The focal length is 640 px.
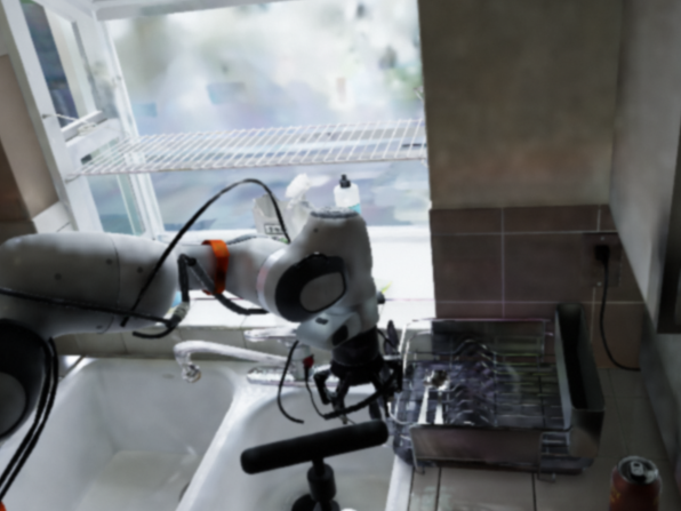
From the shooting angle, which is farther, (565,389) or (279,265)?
(565,389)

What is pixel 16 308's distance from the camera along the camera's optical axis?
616 millimetres

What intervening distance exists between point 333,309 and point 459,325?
1.552 feet

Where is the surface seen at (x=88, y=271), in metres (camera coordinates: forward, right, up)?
(0.646, -0.253, -0.016)

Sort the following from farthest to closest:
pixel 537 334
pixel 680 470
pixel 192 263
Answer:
pixel 537 334
pixel 680 470
pixel 192 263

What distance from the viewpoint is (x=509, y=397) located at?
1.231m

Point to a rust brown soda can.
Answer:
(631, 506)

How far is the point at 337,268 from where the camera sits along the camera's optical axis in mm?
848

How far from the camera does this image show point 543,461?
105.9 cm

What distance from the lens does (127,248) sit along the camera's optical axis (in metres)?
0.684

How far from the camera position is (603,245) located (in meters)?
1.164

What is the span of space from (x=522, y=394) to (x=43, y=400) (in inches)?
34.54

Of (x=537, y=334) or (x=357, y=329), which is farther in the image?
(x=537, y=334)

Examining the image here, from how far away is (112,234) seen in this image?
697mm

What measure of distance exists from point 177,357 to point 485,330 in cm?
60.7

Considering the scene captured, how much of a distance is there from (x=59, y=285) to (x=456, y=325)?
2.798ft

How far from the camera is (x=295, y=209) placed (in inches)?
61.18

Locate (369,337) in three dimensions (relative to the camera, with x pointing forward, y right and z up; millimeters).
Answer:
(939, 43, -120)

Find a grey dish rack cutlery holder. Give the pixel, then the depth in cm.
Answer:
[570,329], 125.6 cm
